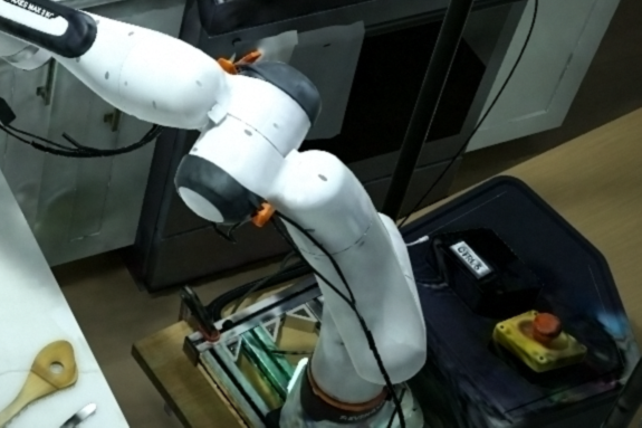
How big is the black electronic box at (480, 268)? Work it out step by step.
Actual size ≈ 15.9 cm
Edge pixels: (447, 232), (519, 310)
Size in pixels = √((519 − 447)² + (310 − 232)²) = 106 px
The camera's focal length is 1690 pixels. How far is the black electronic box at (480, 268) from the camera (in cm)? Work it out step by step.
Distance from the camera = focal length × actual size / size in pixels = 1690 × 15.9 / 106 = 253.5 cm
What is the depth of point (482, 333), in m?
2.499
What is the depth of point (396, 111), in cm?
349.7
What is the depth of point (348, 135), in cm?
348.3
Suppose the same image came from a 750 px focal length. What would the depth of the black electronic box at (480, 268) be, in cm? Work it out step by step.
Distance from the camera = focal length × actual size / size in pixels = 750 × 15.9 / 106 = 112.5 cm
